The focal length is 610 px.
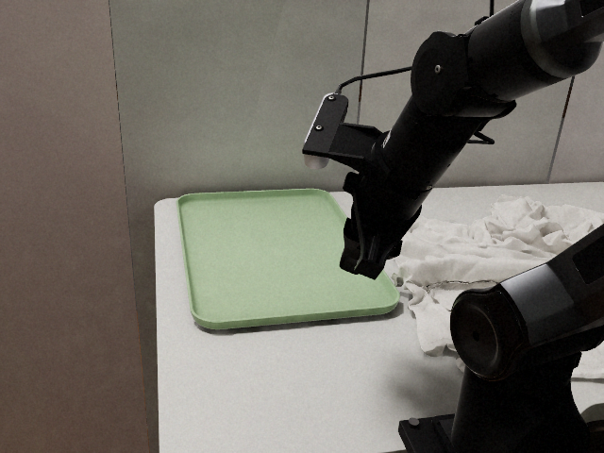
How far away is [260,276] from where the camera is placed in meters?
0.82

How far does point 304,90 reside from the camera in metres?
1.03

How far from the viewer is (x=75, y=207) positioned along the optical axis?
3.446 feet

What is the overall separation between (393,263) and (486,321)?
1.560 ft

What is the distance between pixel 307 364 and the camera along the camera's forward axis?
0.66 m

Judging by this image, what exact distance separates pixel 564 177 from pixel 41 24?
0.99 m

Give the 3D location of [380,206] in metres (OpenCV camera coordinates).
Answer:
(0.068, -0.018, 0.530)

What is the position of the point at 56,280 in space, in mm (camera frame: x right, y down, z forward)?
(-447, 99, 1115)

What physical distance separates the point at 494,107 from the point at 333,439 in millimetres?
330

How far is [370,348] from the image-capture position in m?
0.69

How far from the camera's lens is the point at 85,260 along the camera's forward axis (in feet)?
3.60

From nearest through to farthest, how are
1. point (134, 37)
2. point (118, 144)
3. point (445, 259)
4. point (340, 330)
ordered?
point (340, 330)
point (445, 259)
point (134, 37)
point (118, 144)

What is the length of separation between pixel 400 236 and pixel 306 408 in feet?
0.67

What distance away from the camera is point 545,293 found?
37.3 centimetres

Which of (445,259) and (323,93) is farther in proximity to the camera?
(323,93)

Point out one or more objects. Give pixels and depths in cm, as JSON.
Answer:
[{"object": "green tray", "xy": [259, 246], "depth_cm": 89.4}]

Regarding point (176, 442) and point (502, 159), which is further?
point (502, 159)

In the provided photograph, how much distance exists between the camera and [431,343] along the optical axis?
2.267ft
